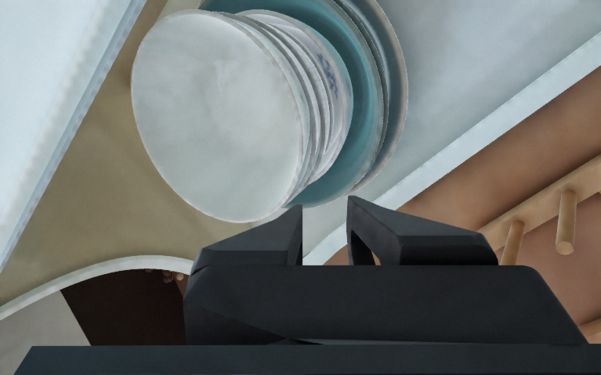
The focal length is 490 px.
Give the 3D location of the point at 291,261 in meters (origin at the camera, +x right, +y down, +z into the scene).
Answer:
(-0.002, 0.017, 0.113)

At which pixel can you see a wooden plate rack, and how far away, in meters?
(561, 195), 0.318 meters

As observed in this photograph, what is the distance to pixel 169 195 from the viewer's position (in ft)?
1.425

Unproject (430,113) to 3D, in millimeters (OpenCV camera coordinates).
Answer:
(93, -53, 351)

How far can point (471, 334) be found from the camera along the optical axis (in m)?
0.082

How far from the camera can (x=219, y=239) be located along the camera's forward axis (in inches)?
17.38

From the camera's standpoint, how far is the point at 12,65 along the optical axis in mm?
124

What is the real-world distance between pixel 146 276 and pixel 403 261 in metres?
0.489

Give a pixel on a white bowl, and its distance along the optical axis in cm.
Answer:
(254, 146), 30.6 cm

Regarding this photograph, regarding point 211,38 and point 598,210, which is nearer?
point 211,38

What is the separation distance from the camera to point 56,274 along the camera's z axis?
1.104 ft

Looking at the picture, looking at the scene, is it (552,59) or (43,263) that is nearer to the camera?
(552,59)

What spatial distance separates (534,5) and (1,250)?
0.307 meters

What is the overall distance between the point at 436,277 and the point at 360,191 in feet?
1.018

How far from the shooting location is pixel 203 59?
0.944 feet

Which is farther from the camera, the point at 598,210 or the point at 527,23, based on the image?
the point at 598,210

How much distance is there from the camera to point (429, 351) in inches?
3.00

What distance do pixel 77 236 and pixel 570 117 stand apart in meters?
0.350

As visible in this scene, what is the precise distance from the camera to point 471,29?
31.7cm
